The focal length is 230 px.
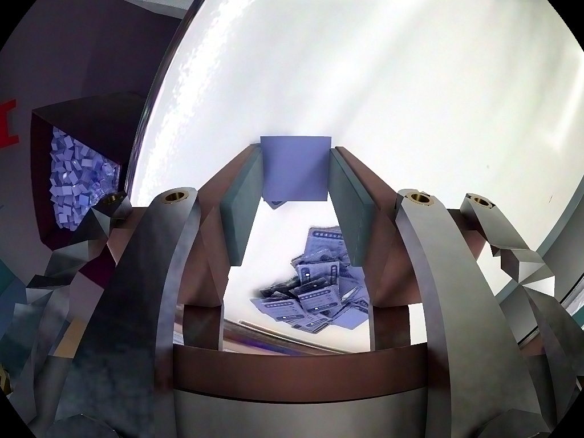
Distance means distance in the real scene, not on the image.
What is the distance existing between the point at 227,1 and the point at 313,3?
0.051m

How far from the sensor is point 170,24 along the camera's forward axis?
599 millimetres

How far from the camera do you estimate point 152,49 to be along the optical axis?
0.647m

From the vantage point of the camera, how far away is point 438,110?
12.1 cm

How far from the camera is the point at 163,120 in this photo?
0.127 metres

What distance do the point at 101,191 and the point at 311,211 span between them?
67.6cm

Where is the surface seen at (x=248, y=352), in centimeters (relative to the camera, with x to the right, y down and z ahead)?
(-4.9, 15.1, 22.9)

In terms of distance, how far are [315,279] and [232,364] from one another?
17.0 centimetres

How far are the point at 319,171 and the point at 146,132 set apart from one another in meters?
0.121

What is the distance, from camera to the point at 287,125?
13.2 cm

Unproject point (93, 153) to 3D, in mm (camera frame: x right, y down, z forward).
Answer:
(-574, -190, 477)

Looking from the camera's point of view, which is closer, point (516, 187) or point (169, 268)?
point (169, 268)

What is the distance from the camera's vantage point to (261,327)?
0.233 meters

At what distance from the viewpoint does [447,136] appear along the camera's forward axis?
129mm

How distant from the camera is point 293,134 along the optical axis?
0.440 feet

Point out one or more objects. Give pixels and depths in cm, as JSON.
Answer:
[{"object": "card", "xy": [291, 311], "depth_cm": 18.8}]

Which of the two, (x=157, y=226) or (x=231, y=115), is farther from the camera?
(x=231, y=115)

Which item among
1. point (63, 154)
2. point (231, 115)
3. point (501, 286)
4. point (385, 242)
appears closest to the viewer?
point (385, 242)
